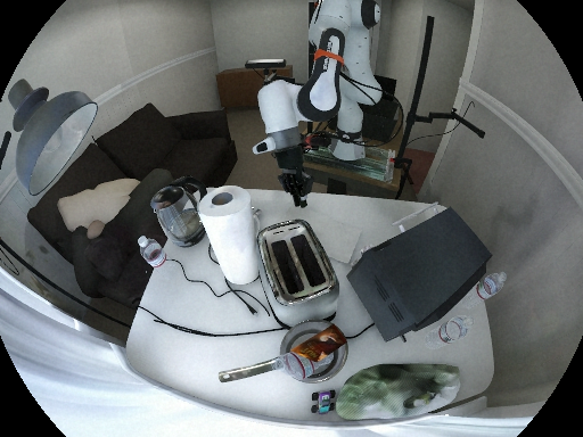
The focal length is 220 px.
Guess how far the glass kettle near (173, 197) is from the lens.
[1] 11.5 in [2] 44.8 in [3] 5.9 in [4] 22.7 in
[4] 22.7 in
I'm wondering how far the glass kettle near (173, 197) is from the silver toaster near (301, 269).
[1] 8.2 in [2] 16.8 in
[2] 16.8 in
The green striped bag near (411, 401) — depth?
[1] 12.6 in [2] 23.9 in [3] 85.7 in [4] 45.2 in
[1] 12.6 in
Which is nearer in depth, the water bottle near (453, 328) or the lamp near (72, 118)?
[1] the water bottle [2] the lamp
[2] the lamp
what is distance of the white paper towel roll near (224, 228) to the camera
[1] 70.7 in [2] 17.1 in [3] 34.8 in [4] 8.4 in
[2] 17.1 in
